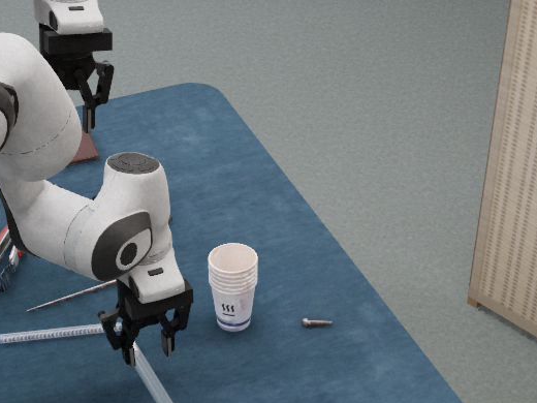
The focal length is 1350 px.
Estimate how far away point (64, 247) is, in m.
1.732
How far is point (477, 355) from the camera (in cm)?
319.9
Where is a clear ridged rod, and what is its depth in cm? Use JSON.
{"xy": [11, 337], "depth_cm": 205.4}
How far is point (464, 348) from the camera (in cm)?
321.9
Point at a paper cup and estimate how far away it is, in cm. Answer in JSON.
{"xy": [224, 255], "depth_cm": 207.3}
